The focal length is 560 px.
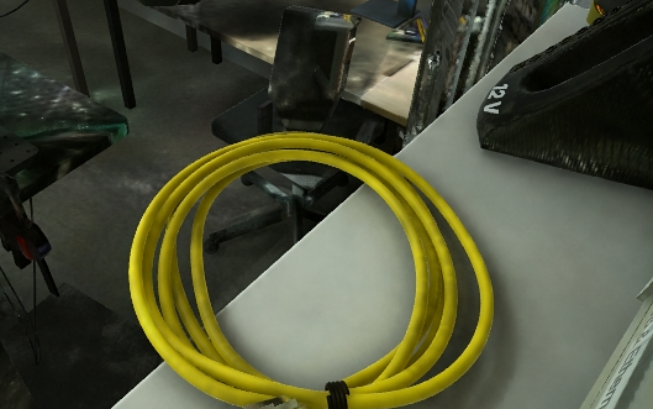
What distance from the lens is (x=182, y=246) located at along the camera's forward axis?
204.5 cm

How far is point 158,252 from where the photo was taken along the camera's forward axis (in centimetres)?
201.5

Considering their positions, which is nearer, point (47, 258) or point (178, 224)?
point (178, 224)

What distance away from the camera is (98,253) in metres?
1.990

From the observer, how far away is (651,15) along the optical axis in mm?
304

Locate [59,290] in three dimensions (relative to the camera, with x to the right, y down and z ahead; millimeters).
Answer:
(-808, 262, 1675)

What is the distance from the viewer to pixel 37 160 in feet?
2.523

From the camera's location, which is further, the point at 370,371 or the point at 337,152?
the point at 337,152

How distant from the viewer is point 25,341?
1545 mm

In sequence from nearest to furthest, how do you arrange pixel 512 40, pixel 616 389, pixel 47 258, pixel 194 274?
pixel 616 389 → pixel 194 274 → pixel 512 40 → pixel 47 258

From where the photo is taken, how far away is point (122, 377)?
4.901 feet

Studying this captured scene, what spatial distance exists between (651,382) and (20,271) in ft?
6.940

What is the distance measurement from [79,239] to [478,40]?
1699 millimetres

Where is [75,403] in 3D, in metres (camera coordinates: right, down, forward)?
(-0.645, 0.511, 1.432)

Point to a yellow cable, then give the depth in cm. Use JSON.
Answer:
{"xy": [279, 402], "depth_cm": 18.5}

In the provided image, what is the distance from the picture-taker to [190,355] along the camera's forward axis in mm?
200

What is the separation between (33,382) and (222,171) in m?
1.472

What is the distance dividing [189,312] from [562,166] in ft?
0.701
